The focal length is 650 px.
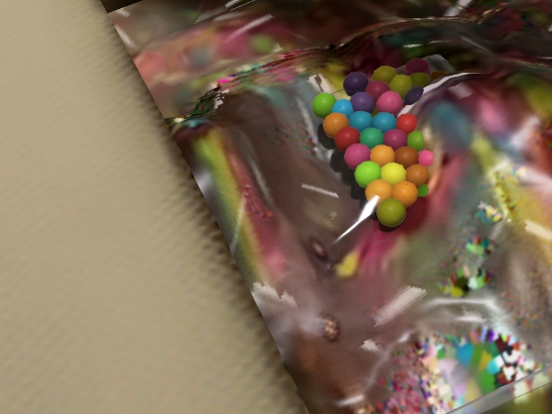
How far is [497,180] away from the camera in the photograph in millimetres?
165

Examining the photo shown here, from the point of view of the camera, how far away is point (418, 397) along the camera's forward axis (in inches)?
6.43

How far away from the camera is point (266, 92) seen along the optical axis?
206 mm

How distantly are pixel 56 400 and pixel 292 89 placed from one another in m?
0.154

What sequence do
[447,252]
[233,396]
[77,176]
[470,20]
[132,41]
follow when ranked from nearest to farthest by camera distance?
1. [233,396]
2. [77,176]
3. [447,252]
4. [470,20]
5. [132,41]

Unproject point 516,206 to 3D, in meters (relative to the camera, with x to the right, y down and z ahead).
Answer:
(0.059, 0.000, 0.164)

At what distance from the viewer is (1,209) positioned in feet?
0.278

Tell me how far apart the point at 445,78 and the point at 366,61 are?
0.033 m

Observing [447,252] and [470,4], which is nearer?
[447,252]

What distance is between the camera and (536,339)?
0.521 ft

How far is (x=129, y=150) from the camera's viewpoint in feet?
0.291

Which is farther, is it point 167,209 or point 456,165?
point 456,165

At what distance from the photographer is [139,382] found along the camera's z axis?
68 mm

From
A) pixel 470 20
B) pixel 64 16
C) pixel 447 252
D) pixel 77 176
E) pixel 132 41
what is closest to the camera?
pixel 77 176

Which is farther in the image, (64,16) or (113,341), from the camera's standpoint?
(64,16)

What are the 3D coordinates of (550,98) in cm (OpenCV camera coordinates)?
(6.9, -2.7, 16.8)

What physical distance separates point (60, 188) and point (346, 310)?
104 millimetres

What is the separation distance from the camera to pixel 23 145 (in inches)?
3.59

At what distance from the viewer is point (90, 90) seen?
0.097 meters

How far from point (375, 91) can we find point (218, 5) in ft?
0.304

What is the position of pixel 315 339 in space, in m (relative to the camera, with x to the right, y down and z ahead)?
(0.010, 0.035, 0.172)
